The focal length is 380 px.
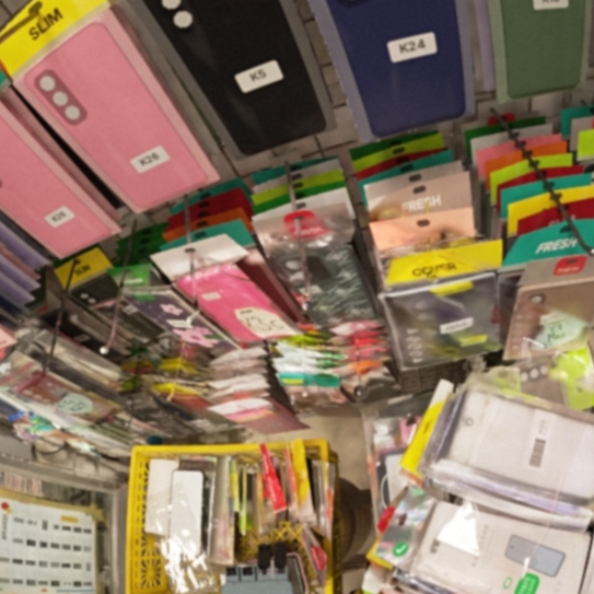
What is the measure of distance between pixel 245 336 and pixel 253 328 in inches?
1.14

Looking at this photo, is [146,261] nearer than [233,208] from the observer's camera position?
No

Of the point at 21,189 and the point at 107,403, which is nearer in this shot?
the point at 21,189

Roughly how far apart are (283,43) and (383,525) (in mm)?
474

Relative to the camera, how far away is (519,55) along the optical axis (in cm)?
21.5

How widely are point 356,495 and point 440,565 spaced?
0.51 m

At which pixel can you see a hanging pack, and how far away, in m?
[211,269], 0.406 m

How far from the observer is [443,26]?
195 mm

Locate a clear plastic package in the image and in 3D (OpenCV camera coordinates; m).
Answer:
(548,398), at (0.251, 0.100, 0.317)

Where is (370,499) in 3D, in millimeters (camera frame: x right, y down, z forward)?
(175, 481, 817)

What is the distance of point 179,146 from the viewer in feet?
0.92

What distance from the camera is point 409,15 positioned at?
190 millimetres

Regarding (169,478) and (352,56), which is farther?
(169,478)

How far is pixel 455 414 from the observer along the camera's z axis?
34.5cm

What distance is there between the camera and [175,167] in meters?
0.30

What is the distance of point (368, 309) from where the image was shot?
0.50 m

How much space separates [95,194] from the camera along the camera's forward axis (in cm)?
31.7

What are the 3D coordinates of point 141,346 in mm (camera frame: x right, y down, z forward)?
(-340, 107, 789)

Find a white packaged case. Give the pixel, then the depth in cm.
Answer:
[457,572], 27.3 cm

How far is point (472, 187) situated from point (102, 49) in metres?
0.40
